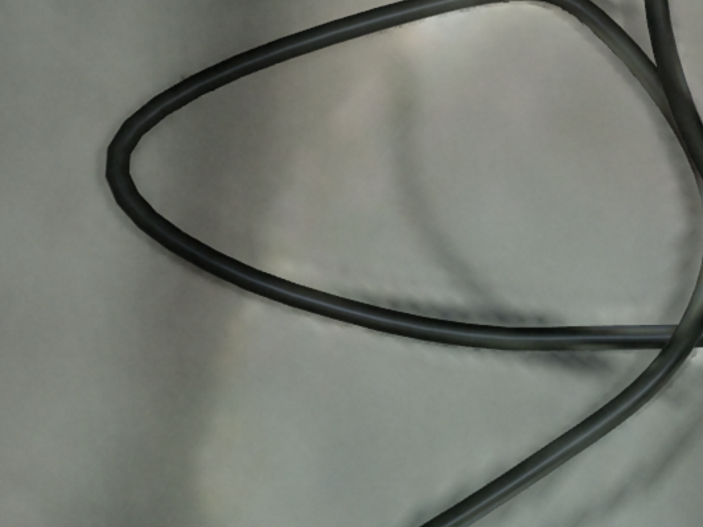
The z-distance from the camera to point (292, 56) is 1.26m.
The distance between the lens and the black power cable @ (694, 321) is 1.21m.
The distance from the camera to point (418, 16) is 1.27m.
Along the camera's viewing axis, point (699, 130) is 1.24m out.
